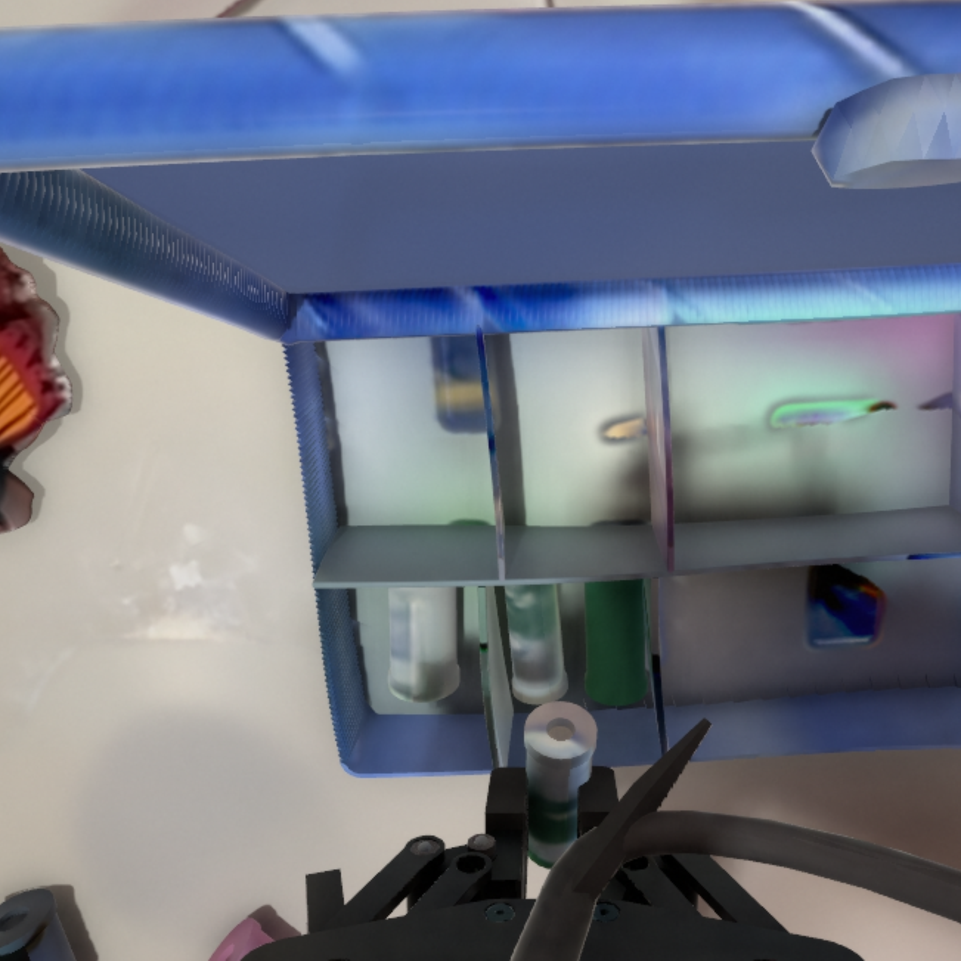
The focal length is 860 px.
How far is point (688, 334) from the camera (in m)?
0.22
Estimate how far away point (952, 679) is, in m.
0.24
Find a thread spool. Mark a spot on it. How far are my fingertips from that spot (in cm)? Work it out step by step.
Where the fingertips would meet: pixel (552, 809), depth ~ 18.4 cm
Thread spool: pixel (430, 626), depth ~ 21.7 cm
Ahead = object depth - fingertip depth = 21.7 - 18.4 = 3.3 cm
Right of the fingertips ~ -3.1 cm
Down from the fingertips ~ -3.0 cm
Distance = sqrt(ahead**2 + right**2 + down**2) = sqrt(3.3**2 + (-3.1)**2 + (-3.0)**2) = 5.4 cm
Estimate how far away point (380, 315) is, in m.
0.18
